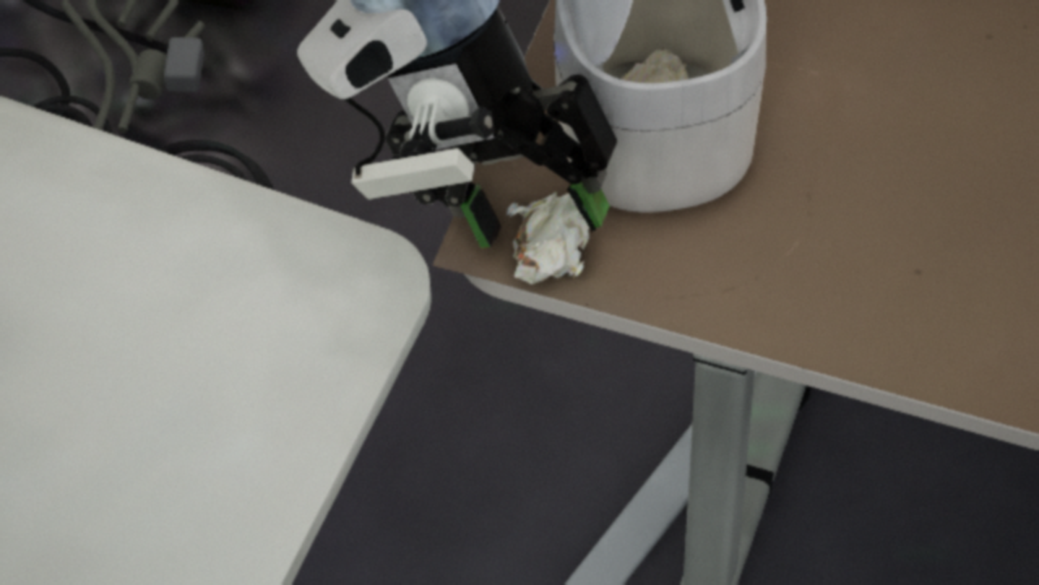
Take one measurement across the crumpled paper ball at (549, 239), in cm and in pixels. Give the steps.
Actual size: about 5.4 cm
Edge pixels: (544, 198), (555, 277)
Size in pixels = sqrt((555 - 544)^2 + (277 - 198)^2) = 80 px
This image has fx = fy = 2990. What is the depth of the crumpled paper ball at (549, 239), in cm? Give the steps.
Distance from the camera = focal length * actual size / size in pixels = 2990 * 5.4 / 80 = 201.8 cm
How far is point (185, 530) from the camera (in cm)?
188.3
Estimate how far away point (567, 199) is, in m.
1.987
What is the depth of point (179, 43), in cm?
314.9
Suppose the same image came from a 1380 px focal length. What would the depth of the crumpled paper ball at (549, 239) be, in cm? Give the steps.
Distance from the camera = focal length * actual size / size in pixels = 1380 * 5.4 / 80 = 93.2 cm
